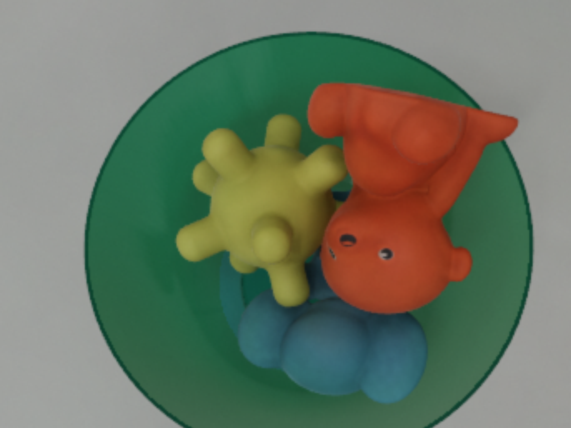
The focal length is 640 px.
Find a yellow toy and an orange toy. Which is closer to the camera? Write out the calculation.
Yellow toy: at (280, 212), depth ≈ 23.0 cm
Orange toy: at (423, 157), depth ≈ 19.0 cm
Compare the depths: 19.0 < 23.0
Closer to the camera: orange toy
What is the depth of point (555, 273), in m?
0.290
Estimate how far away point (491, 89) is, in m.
0.312
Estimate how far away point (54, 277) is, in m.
0.305
